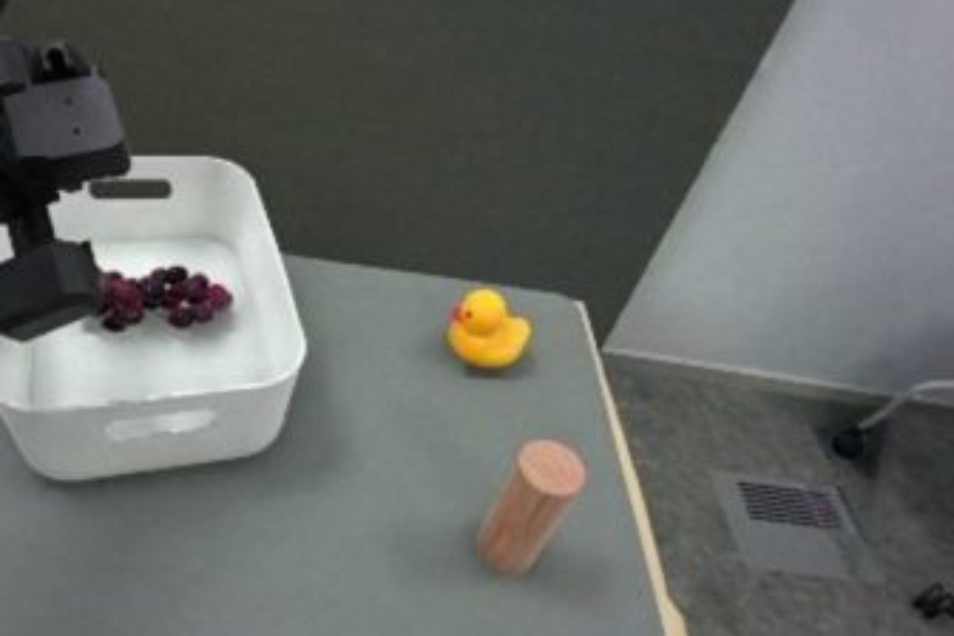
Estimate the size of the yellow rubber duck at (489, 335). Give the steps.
Actual size ≈ 7.3 cm
Endpoints: (458, 306), (516, 359)
Apparent size = √((516 - 458)² + (359 - 306)²) = 79 px
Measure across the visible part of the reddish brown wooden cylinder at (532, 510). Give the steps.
Actual size ≈ 4.1 cm
Endpoints: (500, 493), (556, 523)
Apparent size = √((556 - 500)² + (523 - 493)²) = 64 px
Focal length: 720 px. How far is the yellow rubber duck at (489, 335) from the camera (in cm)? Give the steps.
Distance = focal length × actual size / apparent size = 720 × 7.3 / 79 = 66.5 cm
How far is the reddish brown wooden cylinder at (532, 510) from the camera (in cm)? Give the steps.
Distance = focal length × actual size / apparent size = 720 × 4.1 / 64 = 46.1 cm
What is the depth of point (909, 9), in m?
1.270
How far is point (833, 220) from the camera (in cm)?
157.8
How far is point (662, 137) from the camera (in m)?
1.350
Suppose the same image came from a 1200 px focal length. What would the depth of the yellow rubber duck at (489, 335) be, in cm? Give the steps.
Distance = focal length × actual size / apparent size = 1200 × 7.3 / 79 = 110.9 cm
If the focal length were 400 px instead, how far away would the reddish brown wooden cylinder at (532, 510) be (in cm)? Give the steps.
Distance = focal length × actual size / apparent size = 400 × 4.1 / 64 = 25.6 cm
